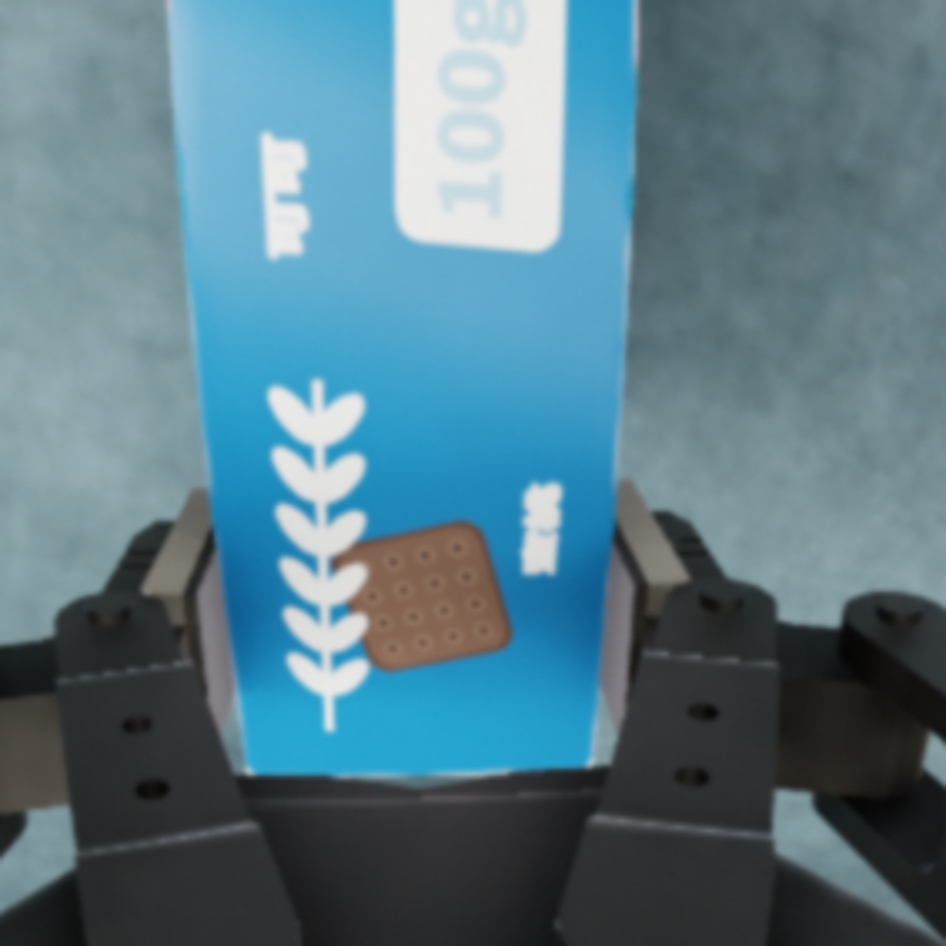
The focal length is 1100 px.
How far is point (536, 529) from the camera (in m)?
0.129
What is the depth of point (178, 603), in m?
0.117
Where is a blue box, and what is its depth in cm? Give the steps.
Pixel: (429, 339)
Endpoints: (178, 172), (634, 172)
Apparent size = 634 - 178 = 456 px
Real size ≈ 4.8 cm
Distance from the camera = focal length × real size / apparent size = 1100 × 4.8 / 456 = 11.6 cm
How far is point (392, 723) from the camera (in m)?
0.140
